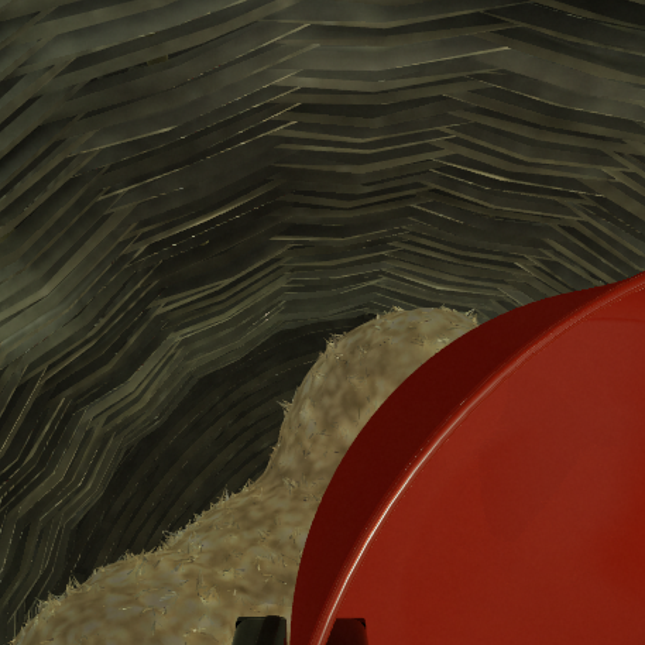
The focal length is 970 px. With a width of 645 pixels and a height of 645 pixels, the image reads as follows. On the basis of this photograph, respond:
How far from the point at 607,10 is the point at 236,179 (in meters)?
0.069

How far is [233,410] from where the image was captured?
27.3 centimetres

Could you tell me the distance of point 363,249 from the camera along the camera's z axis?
0.734ft

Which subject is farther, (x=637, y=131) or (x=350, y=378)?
(x=350, y=378)

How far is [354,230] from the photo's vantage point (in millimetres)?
206

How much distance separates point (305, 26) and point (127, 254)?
6.4 cm

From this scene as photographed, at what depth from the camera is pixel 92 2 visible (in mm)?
110

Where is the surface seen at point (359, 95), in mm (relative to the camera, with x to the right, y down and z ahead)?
(6, -36, 151)

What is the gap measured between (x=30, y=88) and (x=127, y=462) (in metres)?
0.167

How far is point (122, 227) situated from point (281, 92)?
0.039 meters

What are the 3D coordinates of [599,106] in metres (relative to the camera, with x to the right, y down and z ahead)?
(0.043, -0.034, 0.150)

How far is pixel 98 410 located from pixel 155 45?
0.390 ft

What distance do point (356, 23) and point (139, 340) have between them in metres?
0.102

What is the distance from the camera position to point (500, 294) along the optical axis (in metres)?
0.240

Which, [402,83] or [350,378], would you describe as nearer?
[402,83]

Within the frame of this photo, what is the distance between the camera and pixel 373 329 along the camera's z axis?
21.7 centimetres

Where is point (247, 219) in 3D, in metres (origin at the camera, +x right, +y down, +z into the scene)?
(-0.015, -0.020, 0.190)

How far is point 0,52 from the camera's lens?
0.363 feet

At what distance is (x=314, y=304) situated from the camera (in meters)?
0.255

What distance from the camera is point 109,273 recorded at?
0.584ft
